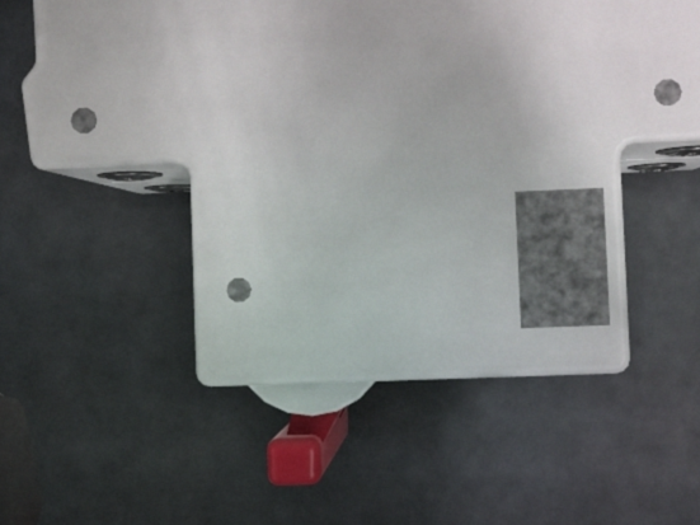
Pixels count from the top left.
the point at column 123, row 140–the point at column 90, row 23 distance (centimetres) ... 1.3
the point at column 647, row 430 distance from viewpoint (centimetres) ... 13.9
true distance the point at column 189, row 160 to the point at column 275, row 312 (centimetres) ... 1.8
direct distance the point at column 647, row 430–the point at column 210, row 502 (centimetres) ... 6.1
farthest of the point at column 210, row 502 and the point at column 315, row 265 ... point at column 210, row 502
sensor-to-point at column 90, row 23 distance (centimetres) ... 10.9
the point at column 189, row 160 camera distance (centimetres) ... 10.8
